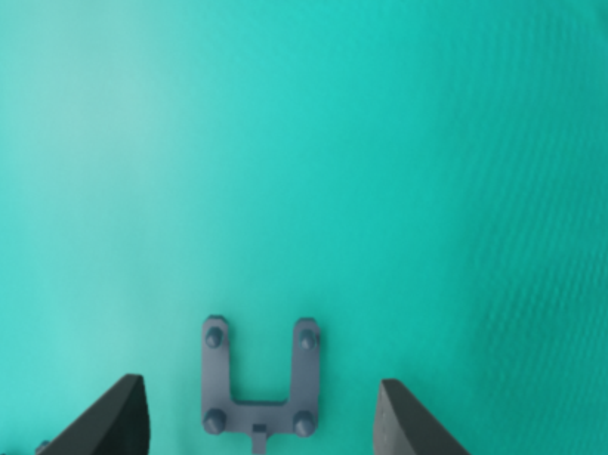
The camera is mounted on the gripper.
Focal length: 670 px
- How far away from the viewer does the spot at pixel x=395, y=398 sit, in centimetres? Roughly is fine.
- 10 centimetres
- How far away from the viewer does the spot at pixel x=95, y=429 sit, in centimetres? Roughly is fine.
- 8 centimetres
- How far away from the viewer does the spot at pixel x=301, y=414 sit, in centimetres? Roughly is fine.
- 12 centimetres
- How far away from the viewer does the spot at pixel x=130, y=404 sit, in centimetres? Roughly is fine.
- 10 centimetres
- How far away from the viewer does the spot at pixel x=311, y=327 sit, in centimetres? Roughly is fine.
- 12 centimetres
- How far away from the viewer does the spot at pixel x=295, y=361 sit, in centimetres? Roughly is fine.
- 12 centimetres
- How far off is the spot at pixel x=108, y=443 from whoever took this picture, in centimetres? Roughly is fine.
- 8 centimetres
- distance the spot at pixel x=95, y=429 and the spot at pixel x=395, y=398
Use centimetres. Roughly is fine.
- 4 centimetres
